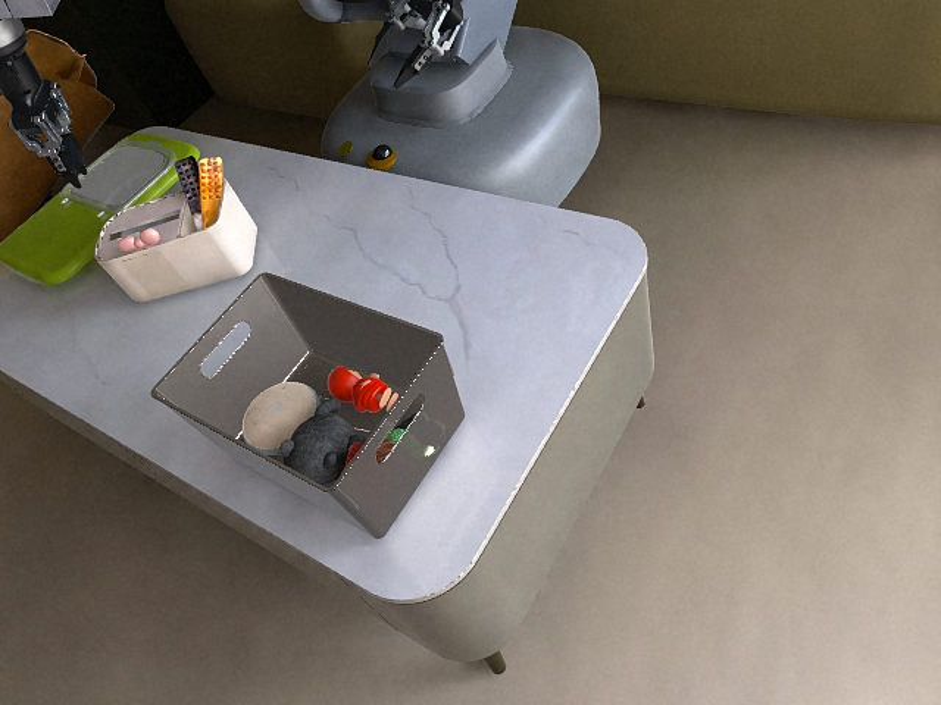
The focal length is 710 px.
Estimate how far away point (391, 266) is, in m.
1.030
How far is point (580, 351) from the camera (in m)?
0.851
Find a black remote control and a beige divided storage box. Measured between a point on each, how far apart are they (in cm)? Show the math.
Black remote control: pixel (187, 182), depth ≈ 109.6 cm
Beige divided storage box: pixel (162, 273), depth ≈ 108.1 cm
Difference across the image ≈ 14.6 cm
Depth difference = 109.6 - 108.1 = 1.5 cm
Straight-line distance = √(difference across the image² + depth difference²) = √(14.6² + 1.5²) = 14.7 cm
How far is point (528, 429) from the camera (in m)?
0.802
